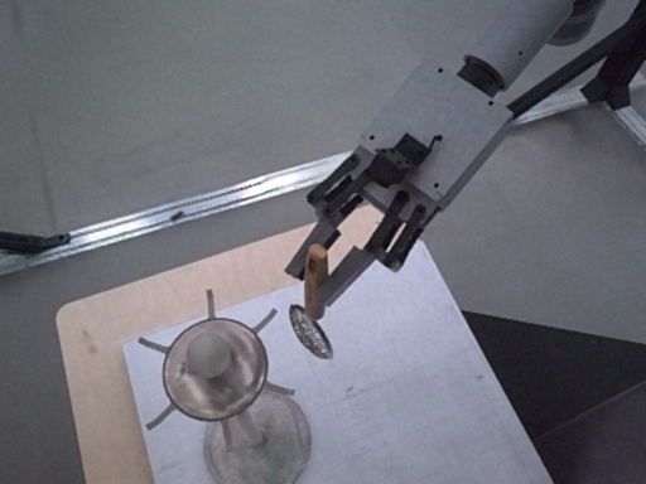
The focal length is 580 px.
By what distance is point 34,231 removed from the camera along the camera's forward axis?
167.6 centimetres

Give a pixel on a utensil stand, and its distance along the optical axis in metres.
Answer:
(210, 380), 0.443 metres

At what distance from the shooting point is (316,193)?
1.638 ft

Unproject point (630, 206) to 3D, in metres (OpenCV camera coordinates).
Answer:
(0.919, -0.108, 1.731)

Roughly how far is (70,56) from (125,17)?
0.253 meters

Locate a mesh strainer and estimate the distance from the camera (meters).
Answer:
(312, 269), 0.488 meters

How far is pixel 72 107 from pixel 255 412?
147.8 centimetres

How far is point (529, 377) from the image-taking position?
3.425 ft

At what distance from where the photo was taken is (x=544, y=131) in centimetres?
186.3

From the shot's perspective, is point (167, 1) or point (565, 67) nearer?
point (565, 67)

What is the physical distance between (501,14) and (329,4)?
1801 millimetres

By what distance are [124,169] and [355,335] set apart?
1180 millimetres

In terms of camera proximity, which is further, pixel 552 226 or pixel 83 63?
pixel 83 63

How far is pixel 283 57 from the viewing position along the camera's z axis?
6.597ft

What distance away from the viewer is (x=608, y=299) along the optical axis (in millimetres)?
1587

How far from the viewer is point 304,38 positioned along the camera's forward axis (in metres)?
2.055

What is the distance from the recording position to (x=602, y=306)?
62.08 inches

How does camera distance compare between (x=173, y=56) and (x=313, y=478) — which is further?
(x=173, y=56)

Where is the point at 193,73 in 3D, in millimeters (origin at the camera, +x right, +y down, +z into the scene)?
(-440, -574, 1972)
